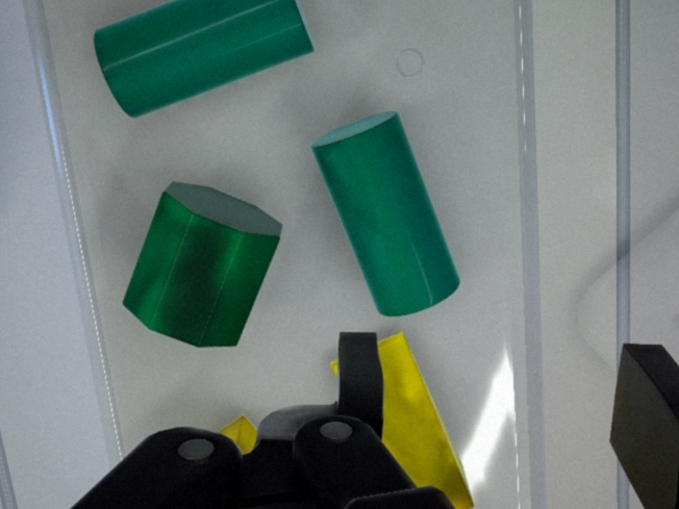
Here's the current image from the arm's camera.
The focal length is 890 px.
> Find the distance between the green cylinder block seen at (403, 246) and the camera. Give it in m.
0.28
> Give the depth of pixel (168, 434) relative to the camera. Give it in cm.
12
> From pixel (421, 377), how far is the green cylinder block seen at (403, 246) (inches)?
2
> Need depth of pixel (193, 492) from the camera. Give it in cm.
11
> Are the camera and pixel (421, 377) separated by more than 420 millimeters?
no
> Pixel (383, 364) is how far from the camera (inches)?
12
